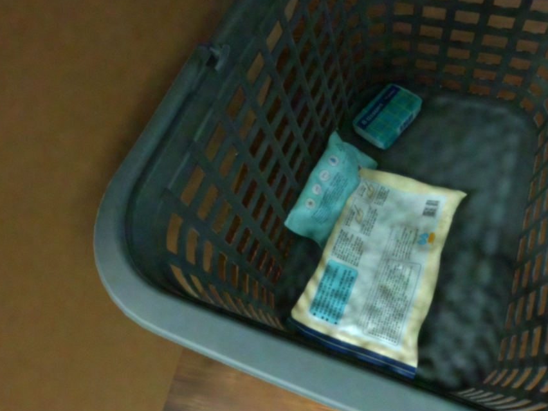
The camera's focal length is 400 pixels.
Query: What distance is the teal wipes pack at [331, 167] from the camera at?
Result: Depth: 0.431 metres.
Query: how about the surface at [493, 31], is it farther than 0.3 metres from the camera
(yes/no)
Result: yes
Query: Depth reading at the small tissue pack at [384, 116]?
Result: The small tissue pack at [384, 116] sits about 0.495 metres away.
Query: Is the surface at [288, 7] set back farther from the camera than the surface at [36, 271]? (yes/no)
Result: yes
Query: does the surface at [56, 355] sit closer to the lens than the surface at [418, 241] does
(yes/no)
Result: yes
